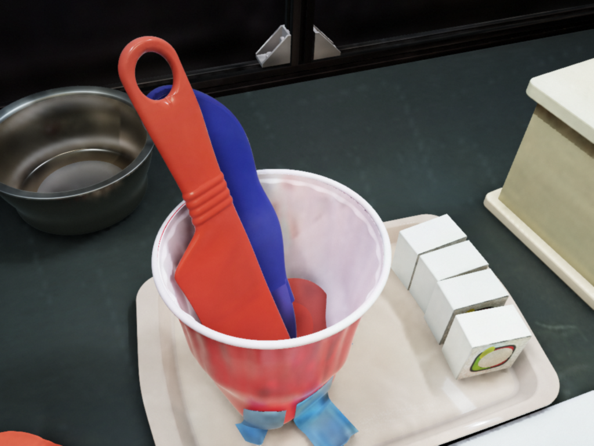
> Who is nearer to the camera, the spot at (8,369) or the spot at (510,128)?
spot at (8,369)
> Figure out the depth difference between the spot at (135,35) and the closer spot at (4,427)
Use m. Leave out the unit.
0.168
> If I'm looking through this camera, how far away is the spot at (561,49) in m? Leave out the unit.
0.593
> Measure the spot at (256,331) to the spot at (4,427), straight line. Use m. Leave out the unit.
0.147
